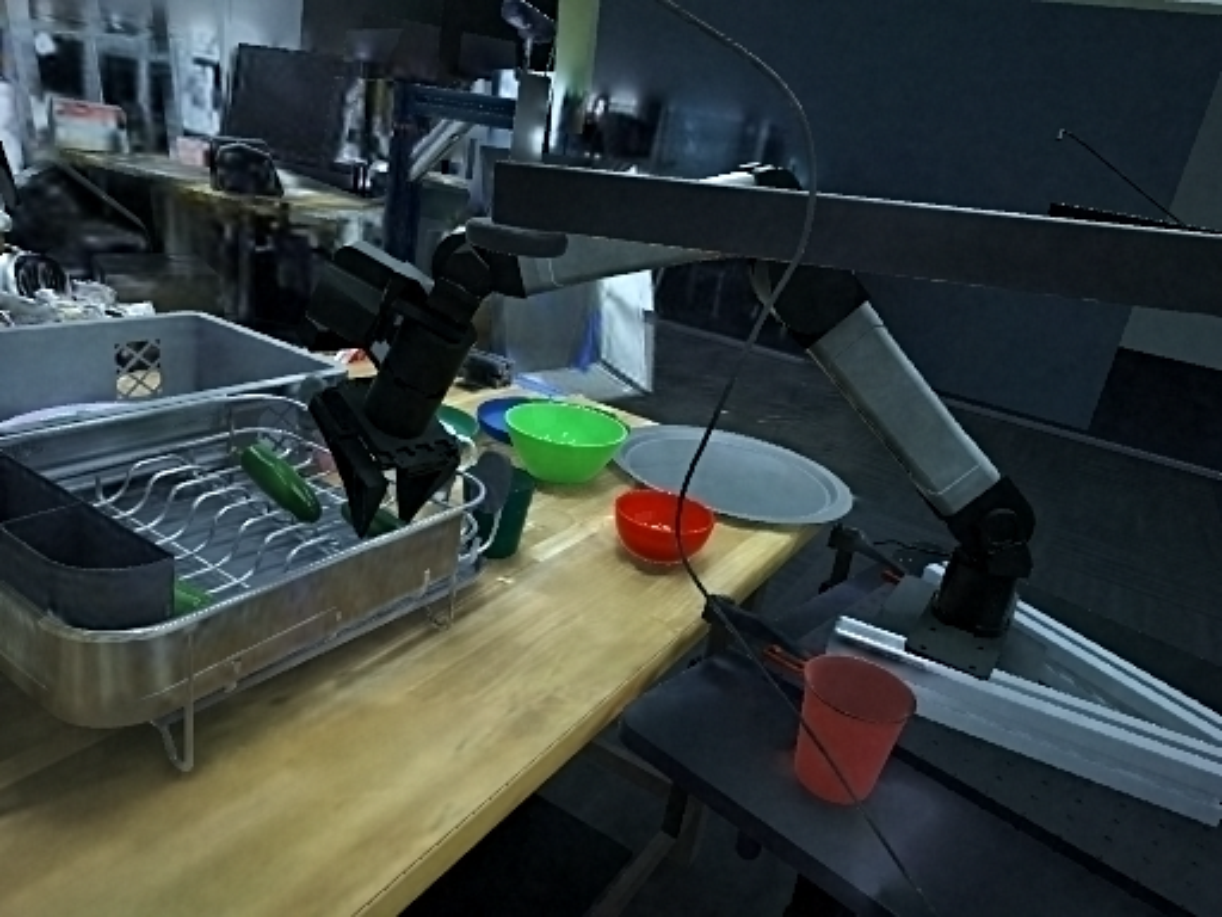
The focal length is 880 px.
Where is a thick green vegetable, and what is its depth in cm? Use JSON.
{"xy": [258, 454], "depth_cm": 83.4}
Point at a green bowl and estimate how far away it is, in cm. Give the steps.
Pixel: (564, 454)
Endpoints: (513, 444), (619, 444)
Span in the image = 619 - 513 = 106 px
Real span ≈ 13.2 cm
Depth = focal length * real span / span in the image = 880 * 13.2 / 106 = 109.6 cm
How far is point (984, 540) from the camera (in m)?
0.725
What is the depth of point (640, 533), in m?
0.916
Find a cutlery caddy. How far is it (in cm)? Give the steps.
Pixel: (46, 533)
Endpoints: (41, 608), (100, 511)
Span in the image = sqrt((100 - 41)^2 + (608 - 511)^2) = 114 px
Real span ≈ 6.9 cm
Depth = focal length * real span / span in the image = 880 * 6.9 / 114 = 53.3 cm
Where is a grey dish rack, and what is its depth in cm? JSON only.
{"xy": [244, 538], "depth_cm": 80.4}
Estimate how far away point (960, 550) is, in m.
0.783
